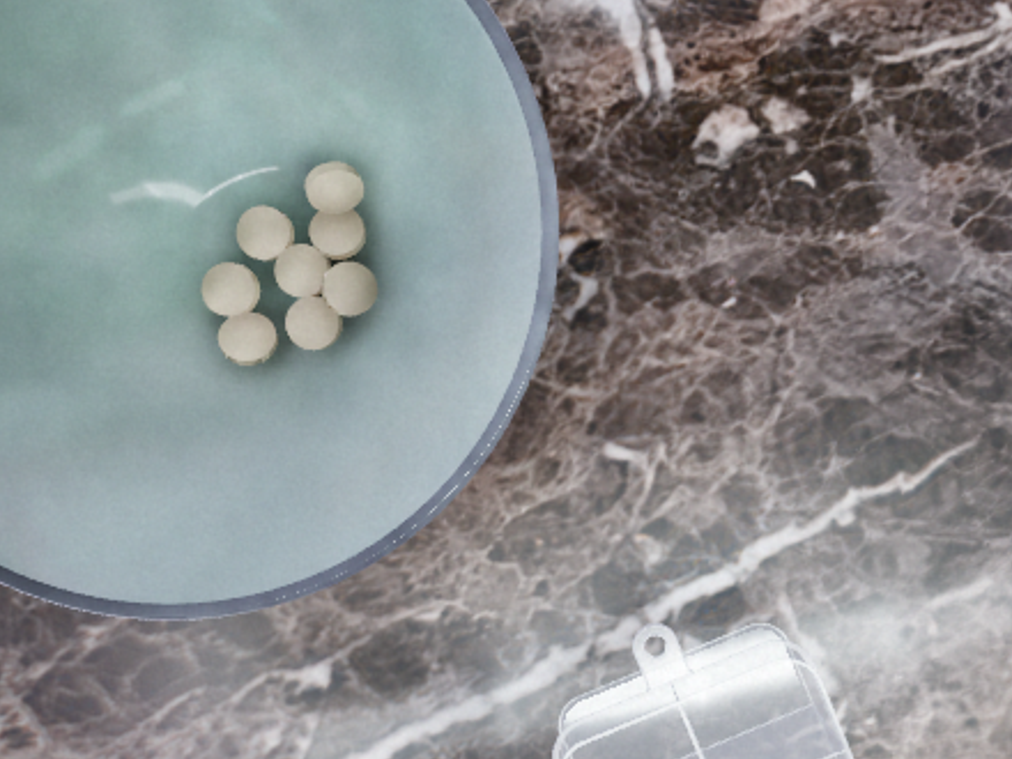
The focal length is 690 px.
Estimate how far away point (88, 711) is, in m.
0.173
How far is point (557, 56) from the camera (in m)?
0.168
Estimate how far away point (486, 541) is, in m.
0.173
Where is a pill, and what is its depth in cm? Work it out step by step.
Location: (254, 235)
Edges: (237, 232), (293, 232)
Size in pixels = 293 - 237 = 56 px
Real size ≈ 1.2 cm
Depth = focal length · real size / size in pixels = 690 · 1.2 / 56 = 14.8 cm
